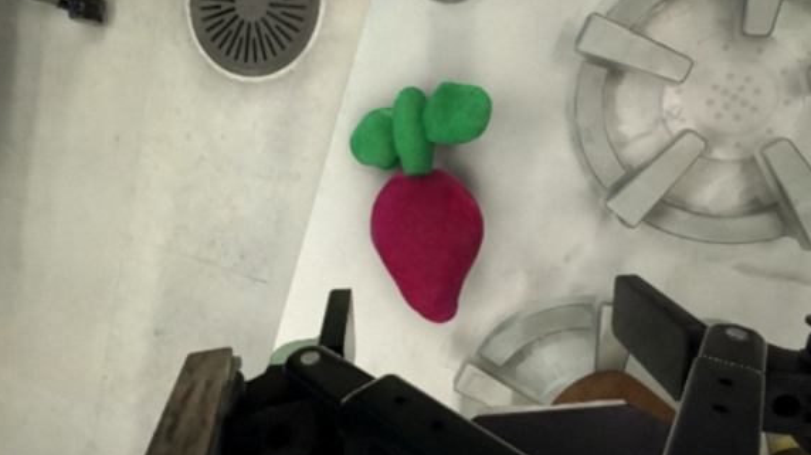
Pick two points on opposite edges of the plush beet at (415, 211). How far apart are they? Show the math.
Physical size ~ 10.4 cm
Edge pixels: (410, 308), (422, 90)
Size in the image = sqrt((422 - 410)**2 + (308 - 90)**2) = 218 px
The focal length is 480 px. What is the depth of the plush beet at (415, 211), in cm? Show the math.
Depth = focal length * physical size / size in the image = 480 * 10.4 / 218 = 22.9 cm
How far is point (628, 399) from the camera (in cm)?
18.6
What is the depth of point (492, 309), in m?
0.253
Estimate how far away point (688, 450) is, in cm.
7.4
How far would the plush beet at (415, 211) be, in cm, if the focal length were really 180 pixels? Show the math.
Depth = focal length * physical size / size in the image = 180 * 10.4 / 218 = 8.6 cm
